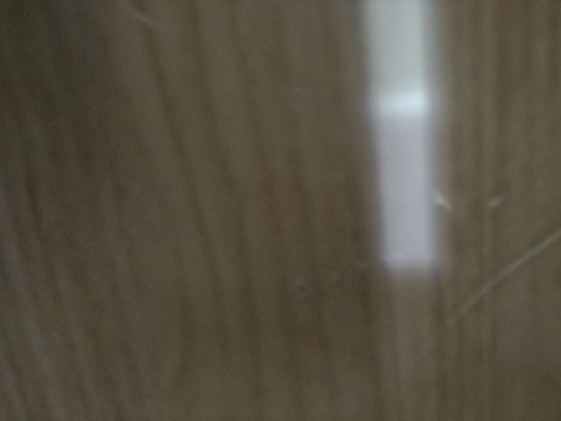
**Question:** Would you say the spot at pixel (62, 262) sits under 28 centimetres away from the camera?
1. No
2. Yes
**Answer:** 2.

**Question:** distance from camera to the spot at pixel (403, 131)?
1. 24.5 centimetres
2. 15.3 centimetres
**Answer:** 2.

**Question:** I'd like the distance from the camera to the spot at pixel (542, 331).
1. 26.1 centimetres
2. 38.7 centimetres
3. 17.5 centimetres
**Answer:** 3.

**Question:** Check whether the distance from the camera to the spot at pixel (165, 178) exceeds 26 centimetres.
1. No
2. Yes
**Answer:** 1.

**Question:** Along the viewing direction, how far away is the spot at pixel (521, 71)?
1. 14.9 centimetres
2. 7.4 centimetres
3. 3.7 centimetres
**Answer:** 1.

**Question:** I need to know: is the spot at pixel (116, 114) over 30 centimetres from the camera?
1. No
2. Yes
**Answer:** 1.

